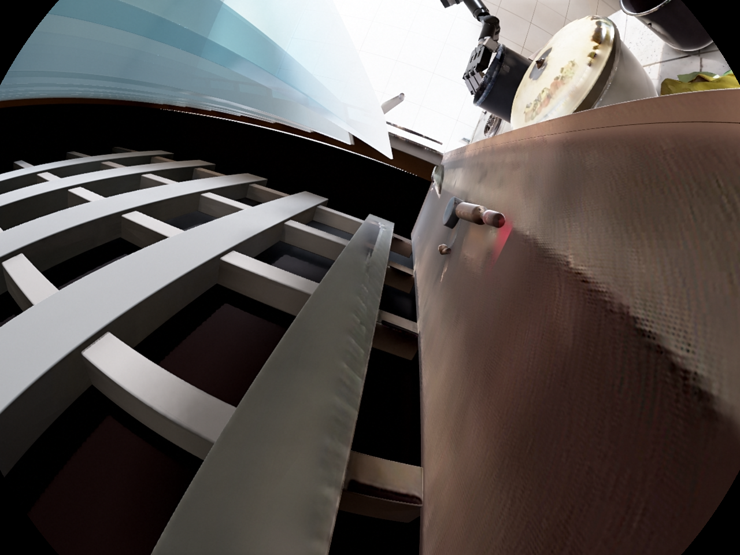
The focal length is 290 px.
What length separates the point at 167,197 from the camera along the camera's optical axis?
325 millimetres

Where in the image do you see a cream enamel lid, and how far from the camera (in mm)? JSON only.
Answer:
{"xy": [551, 89], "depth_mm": 249}

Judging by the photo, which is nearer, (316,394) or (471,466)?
(471,466)

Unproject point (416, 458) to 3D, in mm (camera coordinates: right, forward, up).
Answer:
(35, 185, -136)

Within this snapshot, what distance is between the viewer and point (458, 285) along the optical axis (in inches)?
8.06

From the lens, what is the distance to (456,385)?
143 mm

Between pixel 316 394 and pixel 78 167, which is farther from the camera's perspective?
pixel 78 167

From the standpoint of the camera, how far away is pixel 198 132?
0.593 m

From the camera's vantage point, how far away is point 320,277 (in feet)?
1.302

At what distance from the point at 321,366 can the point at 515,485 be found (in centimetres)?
13.2

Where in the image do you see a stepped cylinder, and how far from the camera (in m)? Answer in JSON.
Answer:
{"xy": [471, 212], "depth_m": 0.189}

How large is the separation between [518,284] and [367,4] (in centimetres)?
177.5

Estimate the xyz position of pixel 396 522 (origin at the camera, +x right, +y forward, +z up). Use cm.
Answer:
(1.7, 13.2, -15.3)

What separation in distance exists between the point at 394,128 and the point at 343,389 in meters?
1.461

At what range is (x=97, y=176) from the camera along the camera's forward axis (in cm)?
30.4

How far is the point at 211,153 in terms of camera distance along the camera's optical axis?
2.014 feet

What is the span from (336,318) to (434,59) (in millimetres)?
1554

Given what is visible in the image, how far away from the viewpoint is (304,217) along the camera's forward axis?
50.3cm

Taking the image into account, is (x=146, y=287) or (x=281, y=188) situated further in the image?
(x=281, y=188)
